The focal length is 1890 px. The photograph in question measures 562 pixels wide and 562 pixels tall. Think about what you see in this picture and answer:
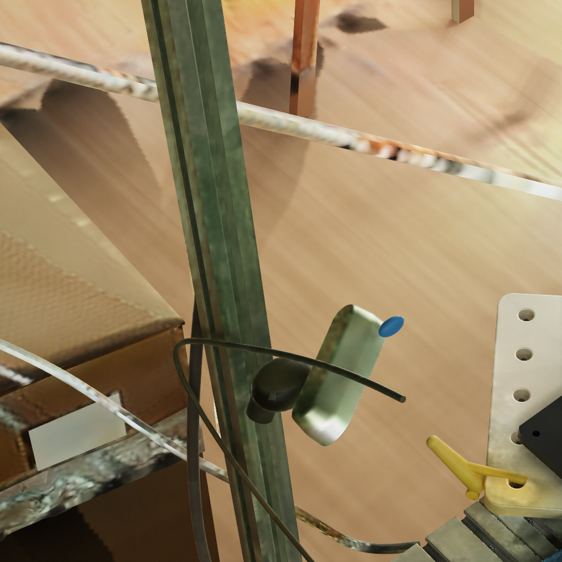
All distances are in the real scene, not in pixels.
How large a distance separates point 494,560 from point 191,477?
336mm

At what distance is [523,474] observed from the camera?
58.98 inches

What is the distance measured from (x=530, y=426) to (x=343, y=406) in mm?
516

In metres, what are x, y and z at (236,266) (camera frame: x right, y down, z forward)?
(-0.025, -0.008, 1.053)

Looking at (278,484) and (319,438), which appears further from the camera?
(278,484)

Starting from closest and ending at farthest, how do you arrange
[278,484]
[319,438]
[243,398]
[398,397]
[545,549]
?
1. [398,397]
2. [319,438]
3. [243,398]
4. [278,484]
5. [545,549]

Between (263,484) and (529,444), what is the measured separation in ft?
1.26

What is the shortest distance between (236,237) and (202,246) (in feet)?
0.07

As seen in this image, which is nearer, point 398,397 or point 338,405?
point 398,397

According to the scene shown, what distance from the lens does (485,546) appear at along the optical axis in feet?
4.84

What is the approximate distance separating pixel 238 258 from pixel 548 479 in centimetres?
53.1

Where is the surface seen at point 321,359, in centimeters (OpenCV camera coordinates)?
(2.3, 4.4, 104.4)

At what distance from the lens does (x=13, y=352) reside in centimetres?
153.8

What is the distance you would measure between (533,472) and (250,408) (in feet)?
1.53

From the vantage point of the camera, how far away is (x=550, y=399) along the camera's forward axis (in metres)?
1.55

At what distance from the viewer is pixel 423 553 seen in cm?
147.4

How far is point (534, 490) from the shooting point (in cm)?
148.7

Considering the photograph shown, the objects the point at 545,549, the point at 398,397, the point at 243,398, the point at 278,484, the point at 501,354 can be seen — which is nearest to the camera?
the point at 398,397

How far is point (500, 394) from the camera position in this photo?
1555 millimetres

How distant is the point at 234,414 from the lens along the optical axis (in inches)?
44.30

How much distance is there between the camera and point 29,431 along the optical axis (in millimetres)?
1708

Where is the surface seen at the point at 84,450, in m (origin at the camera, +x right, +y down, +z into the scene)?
(-0.182, 0.157, 1.756)

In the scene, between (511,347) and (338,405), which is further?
(511,347)
